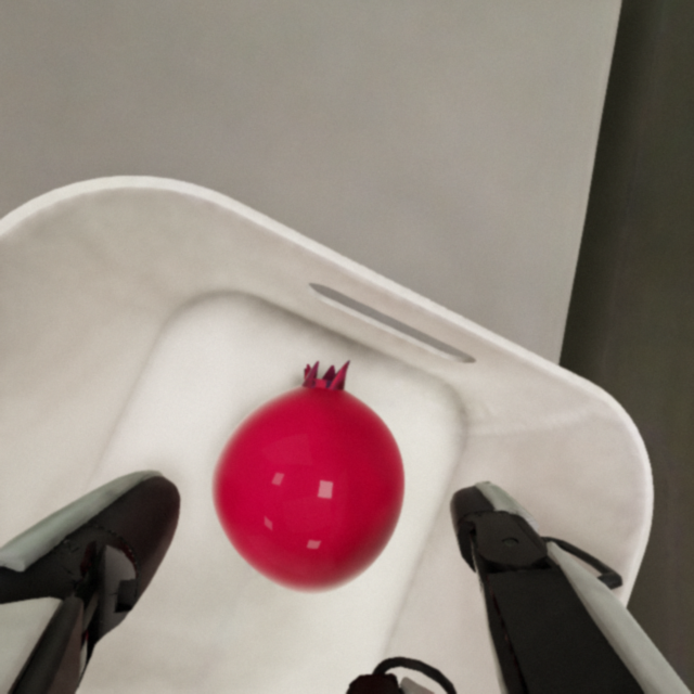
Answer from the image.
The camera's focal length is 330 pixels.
| true distance the red pomegranate seen at x=331, y=495 to the point at x=105, y=446 | 12 centimeters. |
| line length the point at x=36, y=336 to the point at x=72, y=265 | 2 centimeters. |
| the point at x=105, y=446 camera distance | 15 centimeters. |
| range to the point at x=72, y=265 | 9 centimeters. |
| which farther the point at x=217, y=142 vs the point at x=131, y=524 | The point at x=217, y=142. |
| measured depth of the red pomegranate seen at x=331, y=495 | 10 centimeters. |
